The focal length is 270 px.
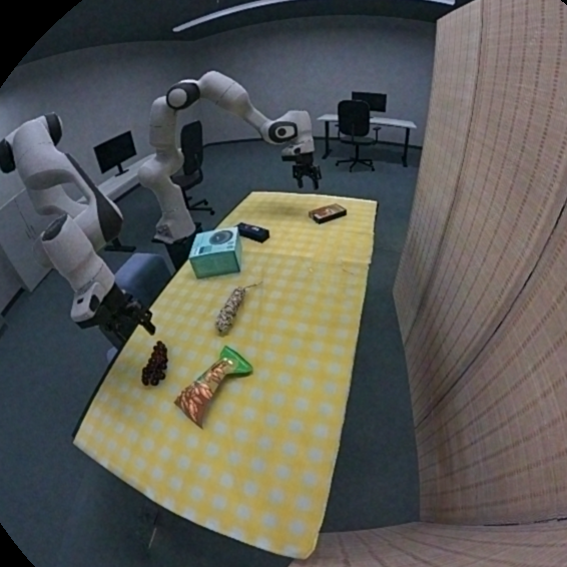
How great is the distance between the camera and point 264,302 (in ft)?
2.657

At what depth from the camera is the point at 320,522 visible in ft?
1.166

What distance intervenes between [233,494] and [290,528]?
0.434 feet

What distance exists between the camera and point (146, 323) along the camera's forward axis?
1.799ft

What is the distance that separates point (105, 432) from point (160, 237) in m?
0.894

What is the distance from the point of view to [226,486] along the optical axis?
430mm

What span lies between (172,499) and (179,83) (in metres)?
1.162

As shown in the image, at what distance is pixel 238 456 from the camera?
1.570 feet

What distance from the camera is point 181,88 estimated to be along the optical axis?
27.18 inches

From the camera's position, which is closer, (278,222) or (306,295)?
(306,295)

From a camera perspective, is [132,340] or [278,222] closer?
[132,340]

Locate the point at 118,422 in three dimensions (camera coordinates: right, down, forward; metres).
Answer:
(-0.453, 0.348, 0.552)

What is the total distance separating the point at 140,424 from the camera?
54.8 cm

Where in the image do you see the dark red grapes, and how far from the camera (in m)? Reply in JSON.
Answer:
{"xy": [160, 359], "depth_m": 0.648}

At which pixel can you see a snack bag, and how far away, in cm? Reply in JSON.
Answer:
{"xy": [192, 408], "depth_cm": 53.6}

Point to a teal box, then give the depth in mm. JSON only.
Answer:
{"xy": [209, 254], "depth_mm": 866}

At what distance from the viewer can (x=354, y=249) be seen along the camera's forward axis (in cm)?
95.8

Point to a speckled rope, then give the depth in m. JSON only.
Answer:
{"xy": [227, 312], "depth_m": 0.735}

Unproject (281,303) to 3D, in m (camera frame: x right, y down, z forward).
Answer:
(-0.005, 0.058, 0.798)

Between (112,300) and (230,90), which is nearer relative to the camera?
(112,300)

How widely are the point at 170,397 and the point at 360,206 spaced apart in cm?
111.1
